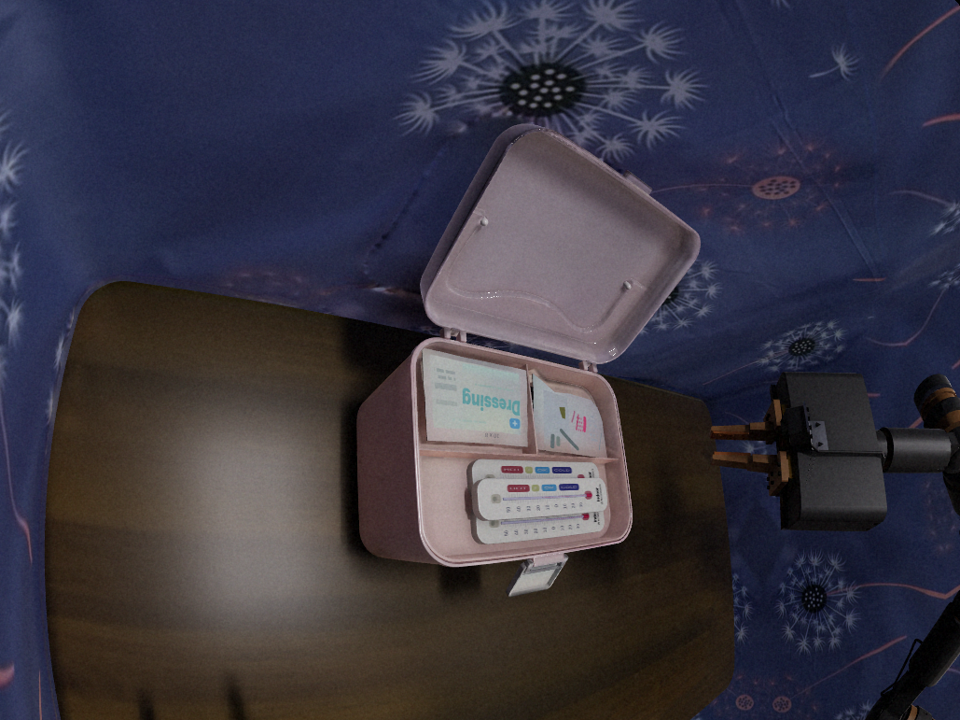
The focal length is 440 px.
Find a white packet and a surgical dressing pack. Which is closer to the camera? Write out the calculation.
White packet: at (553, 431), depth ≈ 37.6 cm
Surgical dressing pack: at (493, 409), depth ≈ 34.0 cm
Comparison: 34.0 < 37.6
Closer to the camera: surgical dressing pack
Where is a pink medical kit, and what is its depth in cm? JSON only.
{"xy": [594, 289], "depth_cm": 38.2}
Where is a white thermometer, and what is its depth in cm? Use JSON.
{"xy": [494, 503], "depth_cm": 31.3}
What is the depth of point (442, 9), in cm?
14.7
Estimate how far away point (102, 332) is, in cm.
29.1
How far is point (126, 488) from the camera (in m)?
0.28
